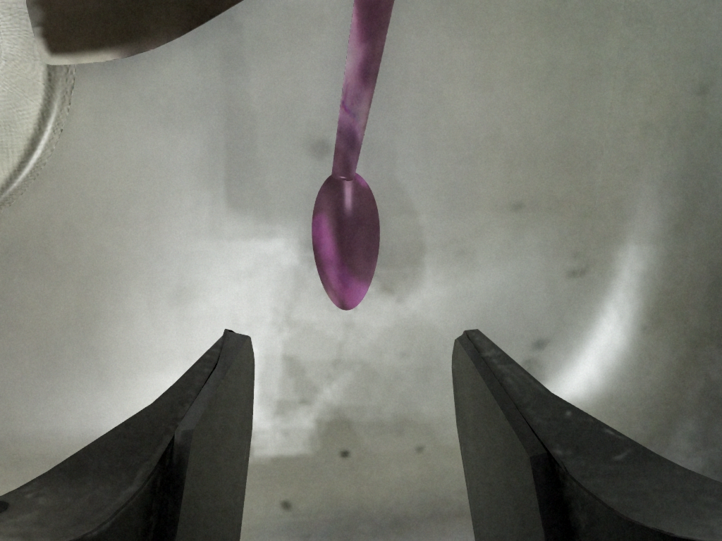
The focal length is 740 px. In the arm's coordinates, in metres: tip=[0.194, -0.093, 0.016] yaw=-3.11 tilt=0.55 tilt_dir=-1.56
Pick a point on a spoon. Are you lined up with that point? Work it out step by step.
Spoon: pixel (345, 234)
Going straight down, the gripper lands at: (341, 229)
Offset right in the image: about 0.001 m
Offset up in the image: about -0.001 m
Image right, in the arm's axes = (cos(yaw), sin(yaw)) = (cos(-3.11), sin(-3.11)) = (-1.000, -0.032)
Image up, in the arm's axes = (-sin(yaw), cos(yaw)) = (0.032, -1.000)
Move = offset right * image right + offset up * image up = 0.001 * (-1.000, -0.032) + (-0.001) * (0.032, -1.000) = (-0.001, 0.001) m
New position = tip + move = (0.194, -0.093) + (-0.001, 0.001) = (0.193, -0.092) m
Distance to move = sqrt((-0.001)^2 + 0.001^2) = 0.001 m
Lined up (within 0.02 m)? 0.001 < 0.02, so yes
